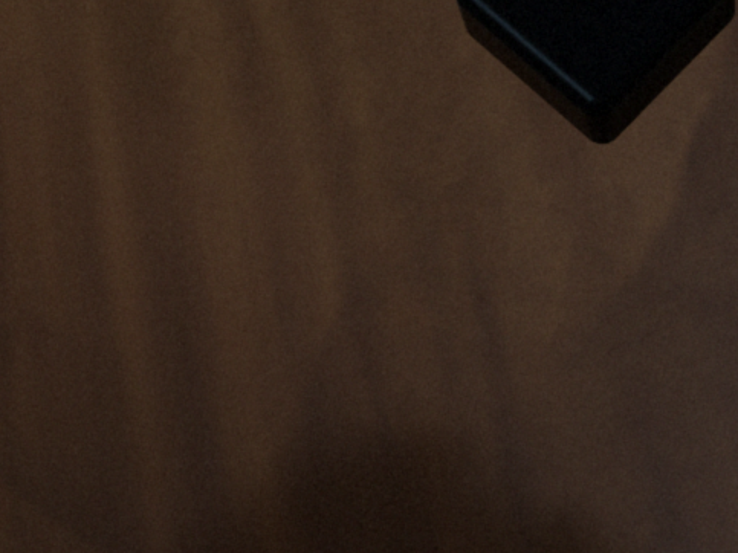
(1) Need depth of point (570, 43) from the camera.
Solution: 447 mm
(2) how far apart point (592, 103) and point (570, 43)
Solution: 13 mm
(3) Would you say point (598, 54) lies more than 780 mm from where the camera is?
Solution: No
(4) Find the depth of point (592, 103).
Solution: 444 mm
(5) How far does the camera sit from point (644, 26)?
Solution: 446 mm
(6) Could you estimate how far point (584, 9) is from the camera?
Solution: 449 mm
